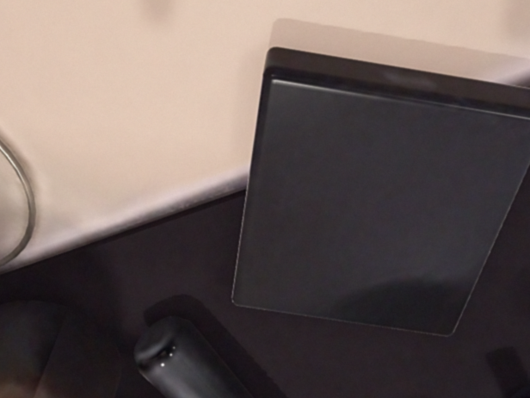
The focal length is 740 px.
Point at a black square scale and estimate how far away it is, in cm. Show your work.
Pixel: (385, 192)
Endpoints: (248, 174), (507, 212)
Apparent size = sqrt((507 - 248)^2 + (212 - 174)^2) = 262 px
True size ≈ 8.6 cm
Depth = focal length * true size / apparent size = 740 * 8.6 / 262 = 24.3 cm
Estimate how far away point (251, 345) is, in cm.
32.2
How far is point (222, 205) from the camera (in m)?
0.271
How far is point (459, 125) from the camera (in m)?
0.221
